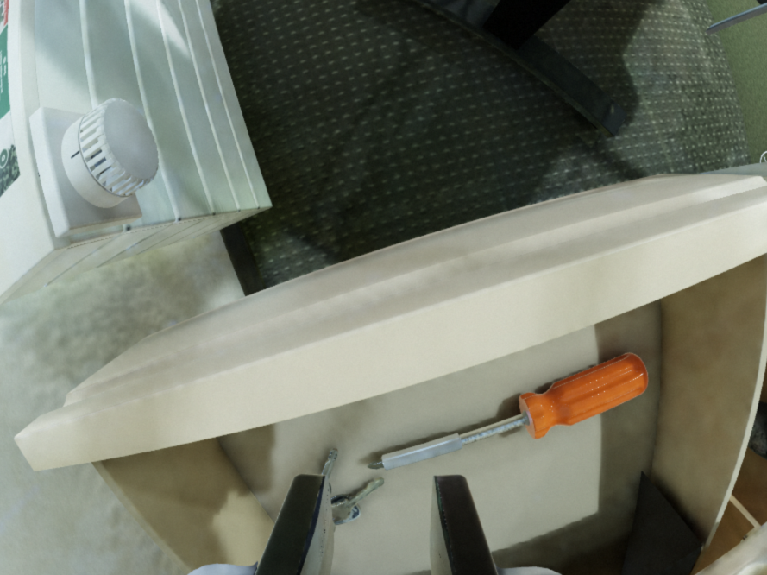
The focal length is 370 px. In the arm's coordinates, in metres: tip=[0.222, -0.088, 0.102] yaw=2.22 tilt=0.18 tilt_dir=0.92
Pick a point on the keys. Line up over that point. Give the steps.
Keys: pixel (341, 514)
Where the gripper would land: (375, 316)
Error right in the picture ~ -0.028 m
Error up in the picture ~ -0.143 m
Picture right, in the arm's axes = (cos(yaw), sin(yaw)) = (cos(2.22), sin(2.22)) = (-0.605, 0.797)
Picture up, in the arm's axes = (-sin(yaw), cos(yaw)) = (-0.797, -0.605)
Move = error right * picture right + error up * picture up = -0.028 * (-0.605, 0.797) + (-0.143) * (-0.797, -0.605) = (0.131, 0.064) m
Goal = tip + move = (0.222, -0.088) + (0.131, 0.064) = (0.353, -0.024) m
Distance to move = sqrt(0.131**2 + 0.064**2) = 0.146 m
Lined up before the move (within 0.02 m)? 0.146 >= 0.02, so no
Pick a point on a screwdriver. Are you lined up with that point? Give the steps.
Screwdriver: pixel (600, 397)
Where the gripper would land: (375, 316)
Error right in the picture ~ 0.132 m
Error up in the picture ~ -0.044 m
Picture right, in the arm's axes = (cos(yaw), sin(yaw)) = (cos(2.22), sin(2.22)) = (-0.605, 0.797)
Picture up, in the arm's axes = (-sin(yaw), cos(yaw)) = (-0.797, -0.605)
Move = error right * picture right + error up * picture up = 0.132 * (-0.605, 0.797) + (-0.044) * (-0.797, -0.605) = (-0.045, 0.132) m
Goal = tip + move = (0.222, -0.088) + (-0.045, 0.132) = (0.177, 0.044) m
Distance to move = sqrt((-0.045)**2 + 0.132**2) = 0.139 m
Lined up (within 0.02 m)? 0.139 >= 0.02, so no
